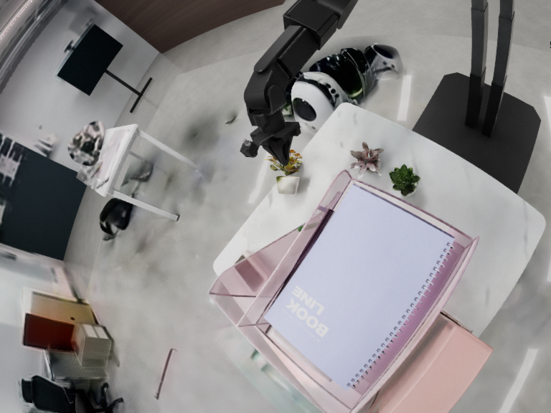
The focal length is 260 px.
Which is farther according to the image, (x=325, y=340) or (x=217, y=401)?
(x=217, y=401)

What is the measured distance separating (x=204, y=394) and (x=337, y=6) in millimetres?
2191

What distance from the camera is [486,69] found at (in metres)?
1.174

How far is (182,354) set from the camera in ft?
5.568

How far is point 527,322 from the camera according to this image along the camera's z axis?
723mm

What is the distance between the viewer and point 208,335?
5.375 feet

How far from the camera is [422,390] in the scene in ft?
0.639

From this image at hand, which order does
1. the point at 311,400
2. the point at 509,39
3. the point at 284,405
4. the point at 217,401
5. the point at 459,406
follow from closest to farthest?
the point at 311,400 < the point at 509,39 < the point at 459,406 < the point at 284,405 < the point at 217,401

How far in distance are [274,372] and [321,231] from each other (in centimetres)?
131.3

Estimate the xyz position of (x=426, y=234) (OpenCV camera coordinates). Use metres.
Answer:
(0.207, 0.038, 0.312)

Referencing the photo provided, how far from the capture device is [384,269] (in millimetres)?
328

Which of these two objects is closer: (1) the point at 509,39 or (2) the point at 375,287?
(2) the point at 375,287

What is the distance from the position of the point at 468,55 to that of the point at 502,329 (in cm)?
177.1

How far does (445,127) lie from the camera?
3.392 feet

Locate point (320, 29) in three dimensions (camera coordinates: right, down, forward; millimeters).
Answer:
(98, -389, 468)

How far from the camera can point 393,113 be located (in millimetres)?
1471

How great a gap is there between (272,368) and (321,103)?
1.598m
